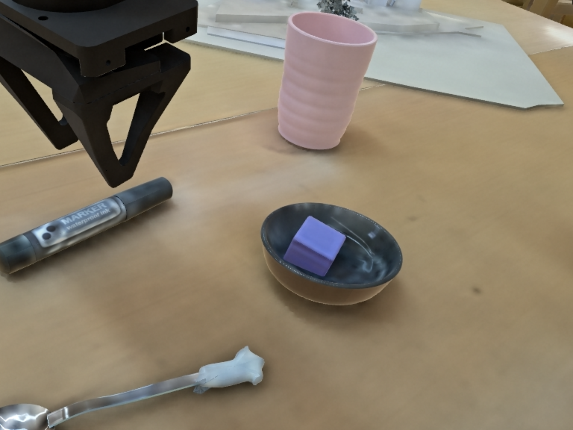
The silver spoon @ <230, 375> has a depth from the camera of 29.5 cm.
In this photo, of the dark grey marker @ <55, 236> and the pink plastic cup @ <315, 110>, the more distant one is the pink plastic cup.
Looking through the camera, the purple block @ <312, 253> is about 35.7 cm away.
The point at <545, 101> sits 73.4 cm from the camera.
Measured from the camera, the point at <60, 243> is 34.4 cm away.
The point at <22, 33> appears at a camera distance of 23.7 cm.
